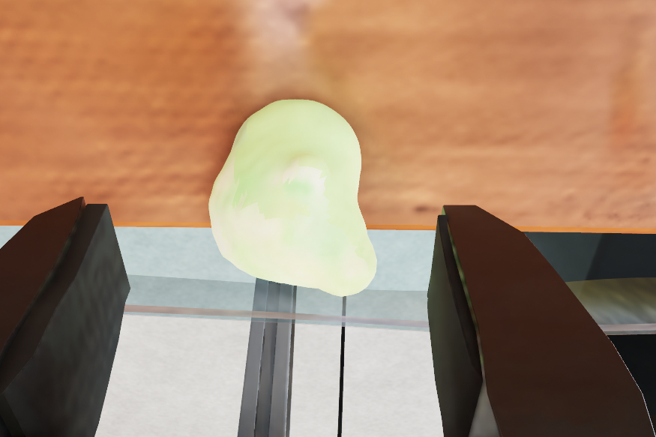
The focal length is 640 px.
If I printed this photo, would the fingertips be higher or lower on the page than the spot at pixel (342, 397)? higher
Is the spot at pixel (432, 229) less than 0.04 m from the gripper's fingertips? no
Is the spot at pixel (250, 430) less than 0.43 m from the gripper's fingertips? yes
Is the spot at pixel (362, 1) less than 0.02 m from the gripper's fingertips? no
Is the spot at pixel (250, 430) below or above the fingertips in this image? below
